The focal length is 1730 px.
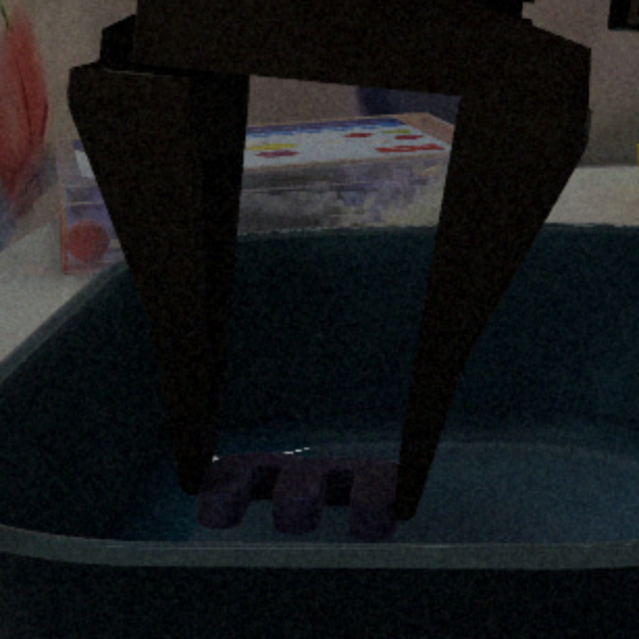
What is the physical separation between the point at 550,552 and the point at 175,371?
0.270ft

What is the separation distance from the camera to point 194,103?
0.899 feet

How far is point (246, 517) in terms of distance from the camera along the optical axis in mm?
421

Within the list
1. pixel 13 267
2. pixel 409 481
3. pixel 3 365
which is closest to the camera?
pixel 409 481

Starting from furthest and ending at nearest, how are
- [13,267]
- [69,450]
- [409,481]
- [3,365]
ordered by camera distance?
[13,267]
[69,450]
[3,365]
[409,481]

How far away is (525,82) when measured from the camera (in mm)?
265

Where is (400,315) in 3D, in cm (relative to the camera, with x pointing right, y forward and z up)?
(2.2, 47.6, 0.1)

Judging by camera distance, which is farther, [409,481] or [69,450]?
[69,450]

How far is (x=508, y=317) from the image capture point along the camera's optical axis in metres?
0.472

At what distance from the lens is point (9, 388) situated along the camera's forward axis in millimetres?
345

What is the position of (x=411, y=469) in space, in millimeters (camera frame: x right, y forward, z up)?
(16, 297, -26)

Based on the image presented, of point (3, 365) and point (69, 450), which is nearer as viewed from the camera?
point (3, 365)

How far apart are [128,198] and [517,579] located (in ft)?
0.292

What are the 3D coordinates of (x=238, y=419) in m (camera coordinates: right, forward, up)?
(-0.022, 0.469, -0.027)

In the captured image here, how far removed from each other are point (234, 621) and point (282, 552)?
0.014 m

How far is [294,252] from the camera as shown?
0.476m

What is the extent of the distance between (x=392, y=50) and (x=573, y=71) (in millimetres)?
27

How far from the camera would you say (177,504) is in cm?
42.6

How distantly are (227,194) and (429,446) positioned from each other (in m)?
0.063

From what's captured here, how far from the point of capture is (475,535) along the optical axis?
40.3 centimetres

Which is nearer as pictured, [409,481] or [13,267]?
[409,481]

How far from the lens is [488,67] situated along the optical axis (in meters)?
0.265
